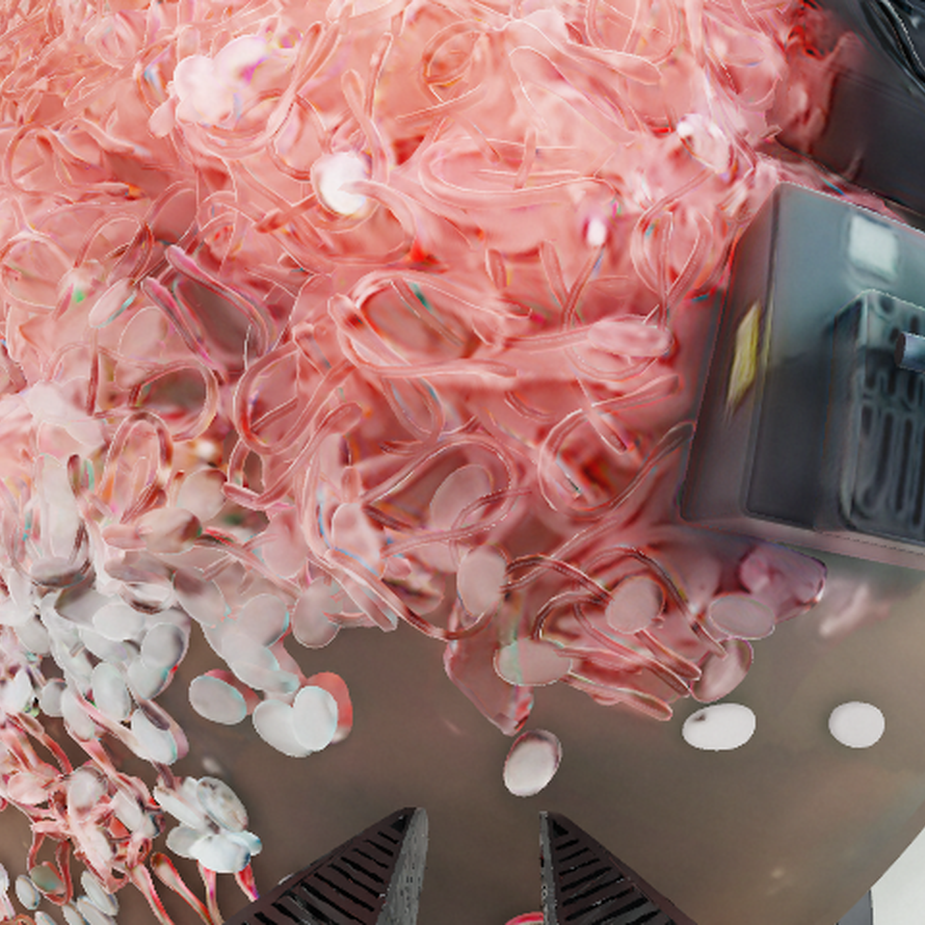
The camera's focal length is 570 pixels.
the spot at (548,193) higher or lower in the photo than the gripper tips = higher
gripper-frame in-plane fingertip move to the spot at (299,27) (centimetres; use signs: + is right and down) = -4.4, -16.4
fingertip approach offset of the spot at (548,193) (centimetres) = 3.6
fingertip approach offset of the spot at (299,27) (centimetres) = 5.0
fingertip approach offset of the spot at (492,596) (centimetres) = 3.3
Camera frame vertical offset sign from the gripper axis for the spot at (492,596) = up
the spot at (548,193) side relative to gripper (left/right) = right
